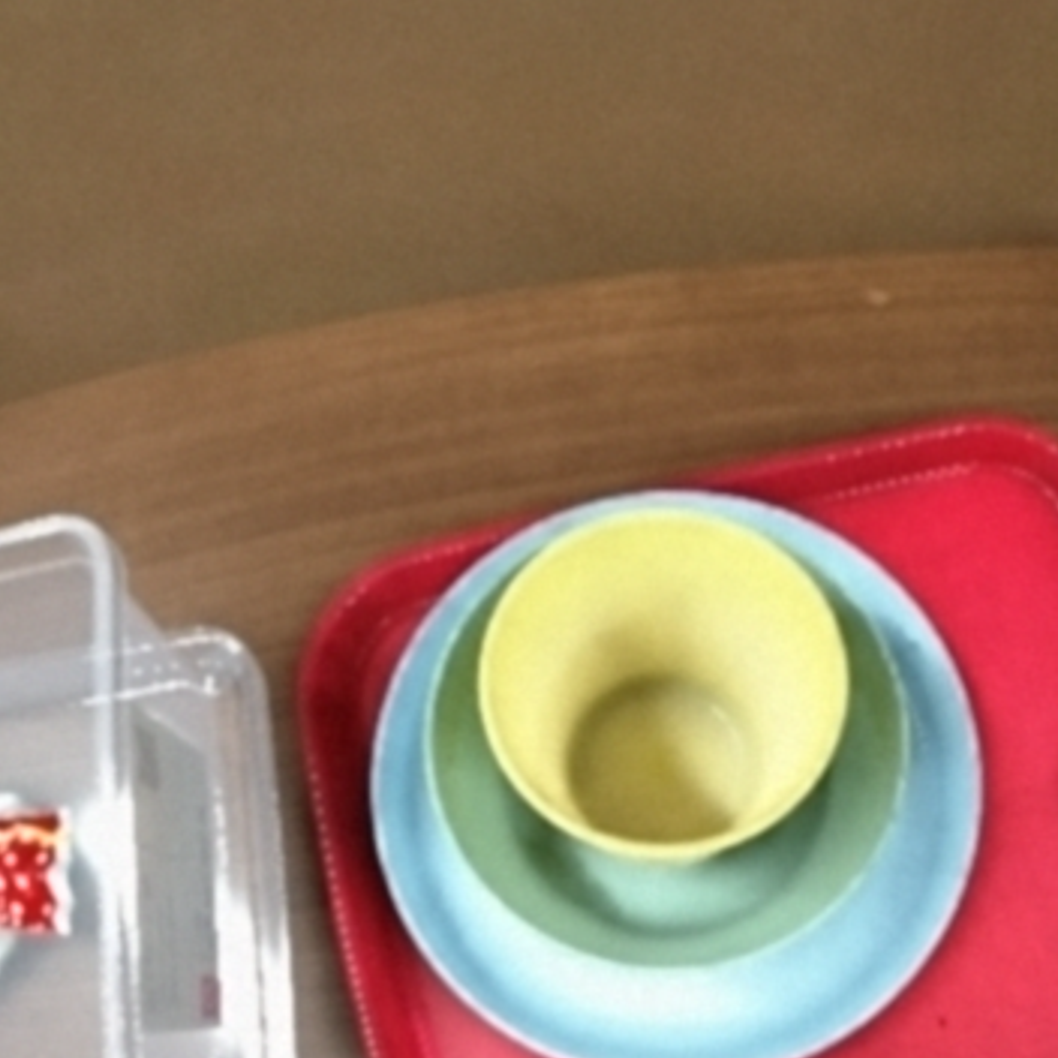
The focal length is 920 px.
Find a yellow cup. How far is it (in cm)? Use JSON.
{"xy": [602, 650], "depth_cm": 24.4}
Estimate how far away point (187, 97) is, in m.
0.25
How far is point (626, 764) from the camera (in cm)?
25.9
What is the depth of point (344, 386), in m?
0.36
